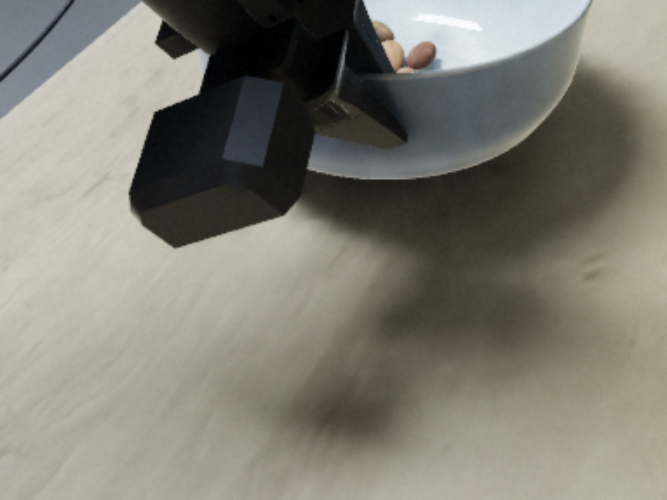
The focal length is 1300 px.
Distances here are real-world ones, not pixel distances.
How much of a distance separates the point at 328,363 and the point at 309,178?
116mm

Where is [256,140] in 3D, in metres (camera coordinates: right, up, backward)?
(-0.024, 0.034, -0.404)

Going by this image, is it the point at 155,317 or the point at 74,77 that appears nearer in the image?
the point at 155,317

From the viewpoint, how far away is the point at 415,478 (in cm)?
45.2

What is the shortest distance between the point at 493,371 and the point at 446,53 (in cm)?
19.6

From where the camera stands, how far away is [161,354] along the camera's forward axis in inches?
19.68

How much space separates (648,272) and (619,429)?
8.8cm

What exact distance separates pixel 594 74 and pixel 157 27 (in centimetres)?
23.1

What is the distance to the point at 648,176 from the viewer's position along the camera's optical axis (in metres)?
0.580

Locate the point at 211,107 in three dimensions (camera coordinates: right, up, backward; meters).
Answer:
(-0.040, 0.046, -0.419)

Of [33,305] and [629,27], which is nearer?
[33,305]

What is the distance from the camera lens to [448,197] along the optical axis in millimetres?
571

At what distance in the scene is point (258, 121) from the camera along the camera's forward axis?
1.336ft

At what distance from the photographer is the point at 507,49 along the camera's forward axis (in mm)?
617

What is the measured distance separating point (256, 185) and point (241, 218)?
1.9 centimetres

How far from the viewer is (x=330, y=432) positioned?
46.9 cm

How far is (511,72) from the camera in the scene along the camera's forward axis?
0.508 m

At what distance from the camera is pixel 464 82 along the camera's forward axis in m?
0.501

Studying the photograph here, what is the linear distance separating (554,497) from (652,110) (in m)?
0.242

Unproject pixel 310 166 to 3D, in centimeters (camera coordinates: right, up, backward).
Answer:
(-1.0, 3.5, -54.4)
